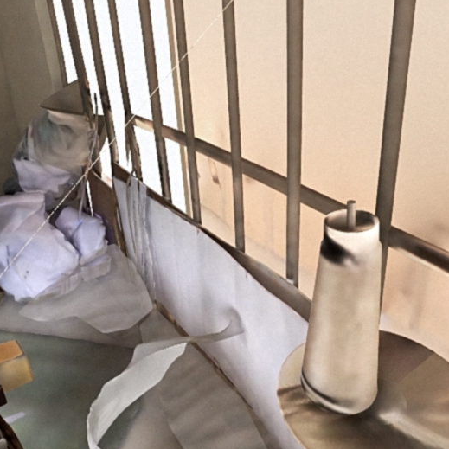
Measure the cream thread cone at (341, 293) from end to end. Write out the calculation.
True span: about 13.3 cm
Edge pixels: (337, 414), (344, 209)
Span in pixels = sqrt((344 - 337)^2 + (414 - 209)^2) = 205 px
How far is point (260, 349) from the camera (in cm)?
55.5
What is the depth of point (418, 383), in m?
0.34
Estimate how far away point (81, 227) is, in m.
1.03
